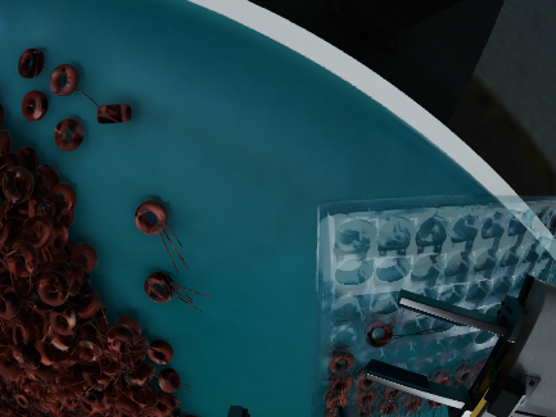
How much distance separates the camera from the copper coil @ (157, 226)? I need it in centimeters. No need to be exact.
22 centimeters

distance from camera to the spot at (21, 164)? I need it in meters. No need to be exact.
0.20 meters

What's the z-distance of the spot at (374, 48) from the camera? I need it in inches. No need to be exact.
22 inches

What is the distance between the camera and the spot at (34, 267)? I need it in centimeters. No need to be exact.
17 centimeters

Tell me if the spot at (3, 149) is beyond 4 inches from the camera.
Yes

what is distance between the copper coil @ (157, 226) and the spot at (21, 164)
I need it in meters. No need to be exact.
0.15 meters

